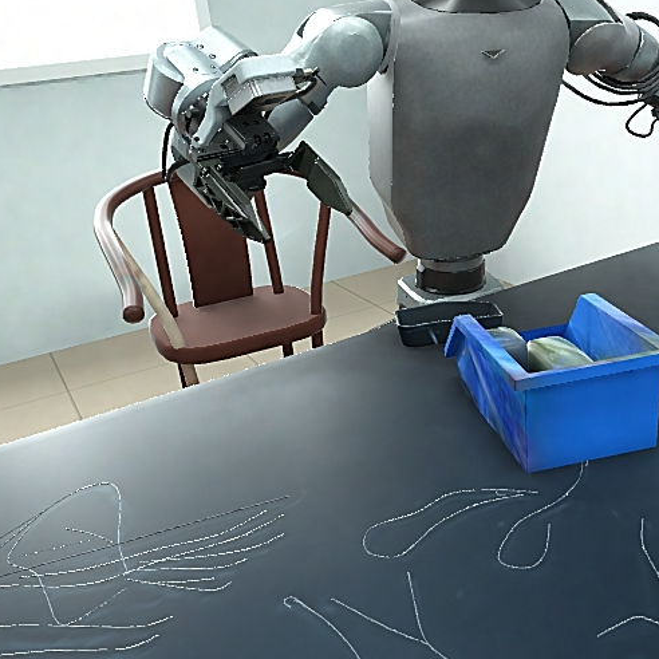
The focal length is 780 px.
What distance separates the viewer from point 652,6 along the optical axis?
88.64 inches

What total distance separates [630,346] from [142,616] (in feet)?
1.320

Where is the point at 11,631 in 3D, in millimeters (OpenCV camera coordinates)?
(-193, 185, 482)

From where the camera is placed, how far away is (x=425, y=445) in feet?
2.049

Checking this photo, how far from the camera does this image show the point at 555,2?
0.860 metres

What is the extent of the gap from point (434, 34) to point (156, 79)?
298mm

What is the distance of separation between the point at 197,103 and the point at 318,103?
0.661 ft

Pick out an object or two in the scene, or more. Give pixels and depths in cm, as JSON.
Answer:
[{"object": "armchair", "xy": [265, 323], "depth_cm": 181.2}, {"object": "blue bin", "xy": [581, 402], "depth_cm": 55.3}]

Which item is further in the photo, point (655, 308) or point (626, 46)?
point (626, 46)

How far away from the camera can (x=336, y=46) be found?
79.9 cm

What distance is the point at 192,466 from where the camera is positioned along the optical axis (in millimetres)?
640

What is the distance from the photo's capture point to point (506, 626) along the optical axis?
427mm

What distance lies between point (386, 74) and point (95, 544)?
22.14 inches

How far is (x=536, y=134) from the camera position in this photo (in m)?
0.893

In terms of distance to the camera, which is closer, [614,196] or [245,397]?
[245,397]

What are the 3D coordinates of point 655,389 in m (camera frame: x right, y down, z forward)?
(0.242, 0.044, 0.560)

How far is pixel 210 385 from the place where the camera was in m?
0.786
